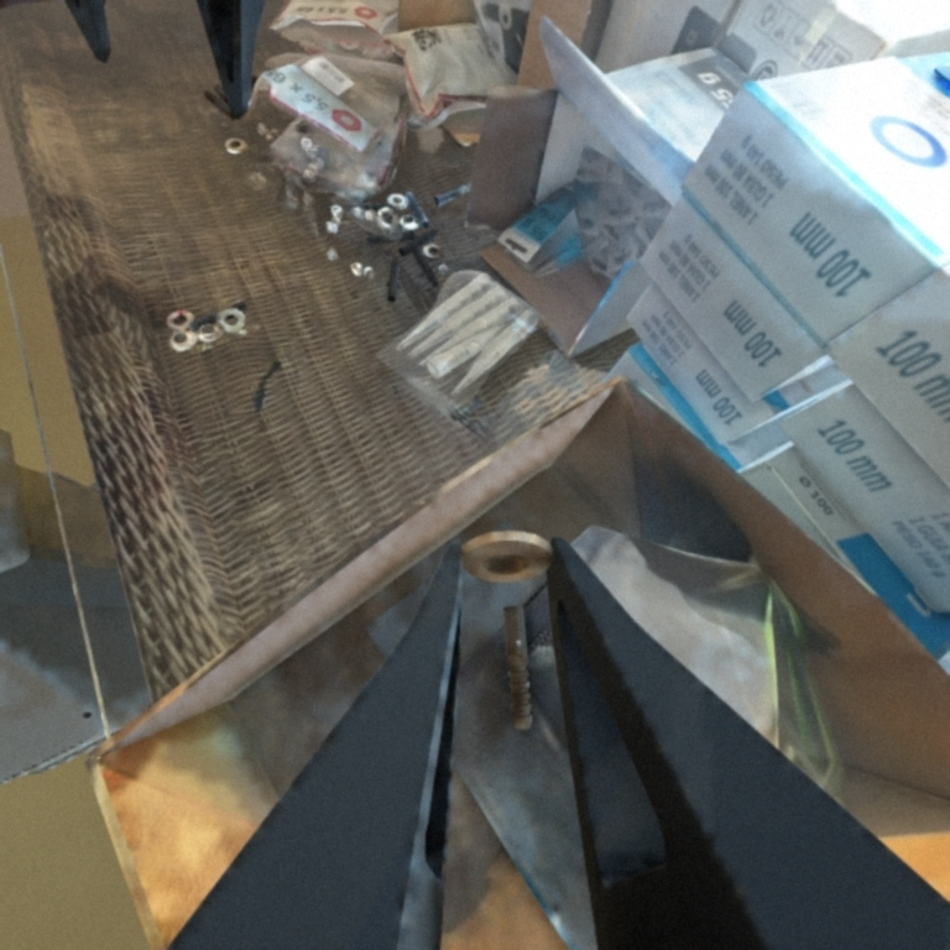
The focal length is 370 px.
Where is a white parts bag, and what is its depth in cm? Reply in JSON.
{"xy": [460, 51], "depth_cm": 45.1}
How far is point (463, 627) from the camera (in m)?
0.20
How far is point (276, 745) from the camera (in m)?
0.17
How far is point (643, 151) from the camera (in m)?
0.27
